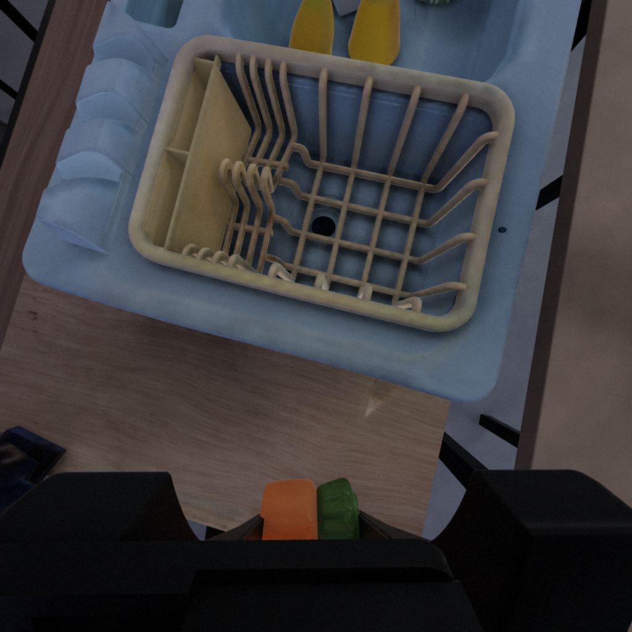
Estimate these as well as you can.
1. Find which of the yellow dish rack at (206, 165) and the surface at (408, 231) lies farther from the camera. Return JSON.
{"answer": "surface at (408, 231)"}
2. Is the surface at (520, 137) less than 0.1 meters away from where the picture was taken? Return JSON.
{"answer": false}
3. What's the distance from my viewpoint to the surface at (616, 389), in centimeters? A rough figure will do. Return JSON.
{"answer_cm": 25}
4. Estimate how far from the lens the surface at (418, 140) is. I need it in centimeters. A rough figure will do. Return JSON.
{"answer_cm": 17}
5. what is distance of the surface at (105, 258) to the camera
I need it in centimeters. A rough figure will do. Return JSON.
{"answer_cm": 15}
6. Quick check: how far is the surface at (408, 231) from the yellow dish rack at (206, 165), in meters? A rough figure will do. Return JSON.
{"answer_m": 0.14}
